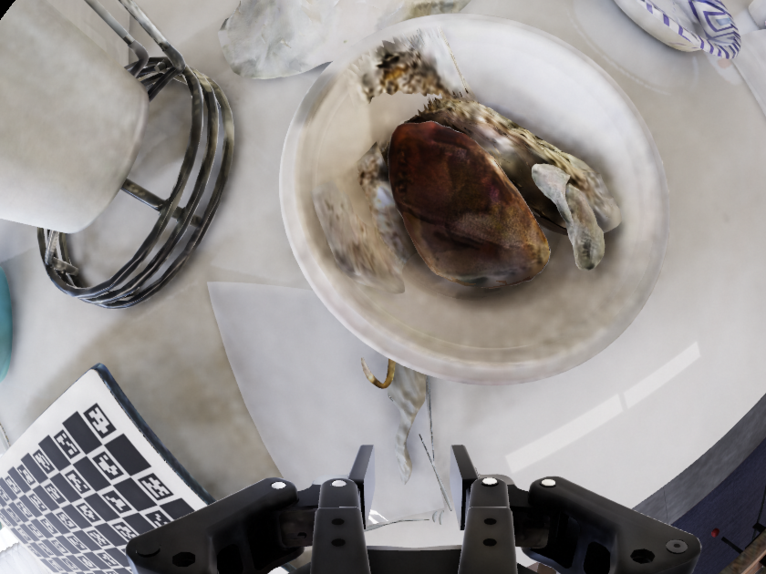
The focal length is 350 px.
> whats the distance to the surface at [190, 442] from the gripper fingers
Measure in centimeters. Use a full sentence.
The surface at [190, 442] is located 13.3 centimeters from the end effector's fingertips.
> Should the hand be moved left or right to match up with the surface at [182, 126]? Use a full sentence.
Relative to my fingers, the surface at [182, 126] is on my left.
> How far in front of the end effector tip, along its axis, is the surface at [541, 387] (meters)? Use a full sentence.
Looking down the gripper's axis, the fingertips are behind the surface at [541, 387] by 0.023 meters.
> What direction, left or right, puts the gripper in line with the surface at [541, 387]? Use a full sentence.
To line up with the surface at [541, 387], the gripper must shift right.
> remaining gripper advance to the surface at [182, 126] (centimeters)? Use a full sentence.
The forward offset of the surface at [182, 126] from the gripper's fingertips along the tool axis is 1.9 centimeters.
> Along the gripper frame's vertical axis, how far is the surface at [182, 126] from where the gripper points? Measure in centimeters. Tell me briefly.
It's 18.7 centimeters up.
